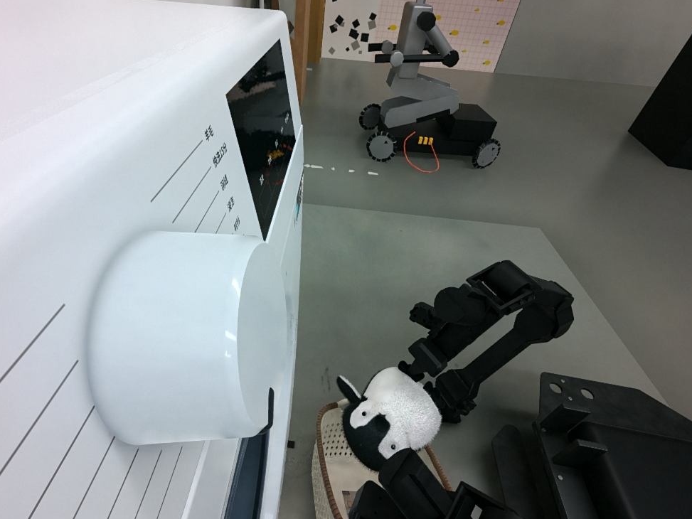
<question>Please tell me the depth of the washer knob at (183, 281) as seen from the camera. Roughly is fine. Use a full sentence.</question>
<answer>The picture puts the washer knob at (183, 281) at a depth of 3 inches.</answer>
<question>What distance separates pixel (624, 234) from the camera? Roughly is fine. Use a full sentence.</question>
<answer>Pixel (624, 234) has a depth from the camera of 72 inches.</answer>
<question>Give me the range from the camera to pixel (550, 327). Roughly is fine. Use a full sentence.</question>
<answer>From where the picture was taken, pixel (550, 327) is about 30 inches away.</answer>
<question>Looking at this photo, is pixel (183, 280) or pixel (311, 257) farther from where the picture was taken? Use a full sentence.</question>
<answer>Given pixel (183, 280) and pixel (311, 257), the farther one from the lens is pixel (311, 257).</answer>
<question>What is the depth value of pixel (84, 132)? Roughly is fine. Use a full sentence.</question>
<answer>Relative to the camera, pixel (84, 132) sits at a depth of 3 inches.</answer>
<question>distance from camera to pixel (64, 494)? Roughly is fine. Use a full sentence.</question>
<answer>Pixel (64, 494) lies at roughly 2 inches from the camera.</answer>
